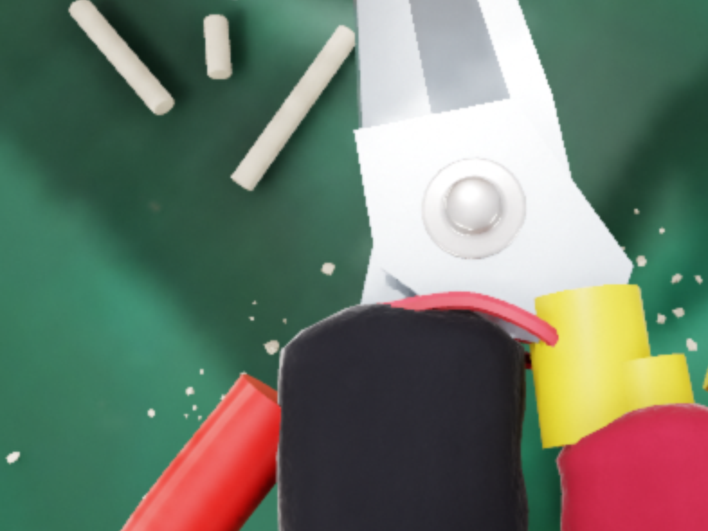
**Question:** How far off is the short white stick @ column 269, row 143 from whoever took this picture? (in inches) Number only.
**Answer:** 7.3

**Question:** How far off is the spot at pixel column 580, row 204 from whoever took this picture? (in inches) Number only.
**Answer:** 3.8

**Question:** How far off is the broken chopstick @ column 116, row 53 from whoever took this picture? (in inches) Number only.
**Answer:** 7.8

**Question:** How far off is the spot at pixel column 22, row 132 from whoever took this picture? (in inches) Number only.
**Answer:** 8.0

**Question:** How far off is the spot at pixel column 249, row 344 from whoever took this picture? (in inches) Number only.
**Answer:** 7.2

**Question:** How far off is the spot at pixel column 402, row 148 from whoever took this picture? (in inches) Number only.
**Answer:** 4.0

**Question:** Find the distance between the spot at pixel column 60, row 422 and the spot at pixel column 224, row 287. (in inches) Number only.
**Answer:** 1.4

